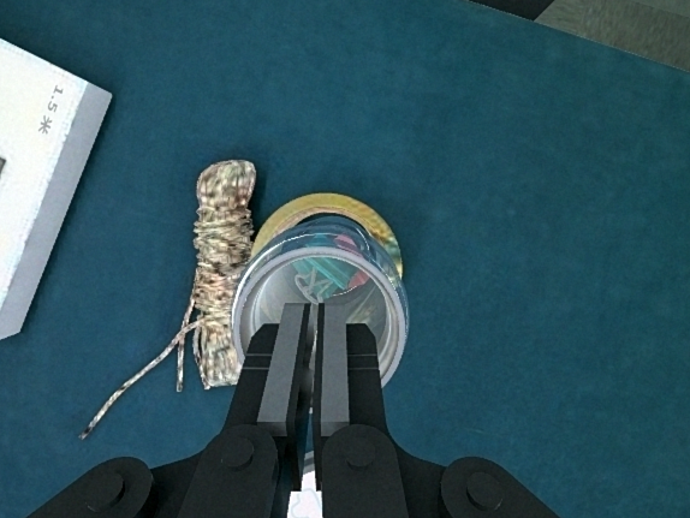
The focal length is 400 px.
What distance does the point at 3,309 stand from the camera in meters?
0.29

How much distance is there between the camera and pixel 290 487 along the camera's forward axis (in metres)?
0.08

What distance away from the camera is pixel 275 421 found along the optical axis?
70 millimetres

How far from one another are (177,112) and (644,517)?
0.51 metres

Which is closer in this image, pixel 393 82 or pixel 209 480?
pixel 209 480

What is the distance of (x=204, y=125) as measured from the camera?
12.05 inches

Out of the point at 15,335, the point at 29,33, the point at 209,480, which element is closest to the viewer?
the point at 209,480

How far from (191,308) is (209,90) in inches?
6.62

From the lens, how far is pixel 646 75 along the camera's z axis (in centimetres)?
30.4

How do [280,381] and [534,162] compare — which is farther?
[534,162]

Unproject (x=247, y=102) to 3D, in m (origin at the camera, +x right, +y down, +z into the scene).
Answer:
(-0.074, -0.119, 0.304)

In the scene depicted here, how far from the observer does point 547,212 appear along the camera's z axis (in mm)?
316

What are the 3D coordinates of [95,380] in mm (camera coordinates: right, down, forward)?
(-206, 100, 330)

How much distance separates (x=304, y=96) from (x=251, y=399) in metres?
0.27

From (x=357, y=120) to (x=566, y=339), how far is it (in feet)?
0.80

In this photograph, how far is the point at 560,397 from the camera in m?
0.33

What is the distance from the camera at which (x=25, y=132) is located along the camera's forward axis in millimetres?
276

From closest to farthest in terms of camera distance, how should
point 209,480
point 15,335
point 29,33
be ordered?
1. point 209,480
2. point 29,33
3. point 15,335

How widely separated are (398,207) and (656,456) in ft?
1.00

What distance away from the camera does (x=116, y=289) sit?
1.052ft

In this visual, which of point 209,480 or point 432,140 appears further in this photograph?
point 432,140

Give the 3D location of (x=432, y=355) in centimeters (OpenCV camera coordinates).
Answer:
(7.2, 7.9, 32.9)

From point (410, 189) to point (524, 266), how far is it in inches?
4.35
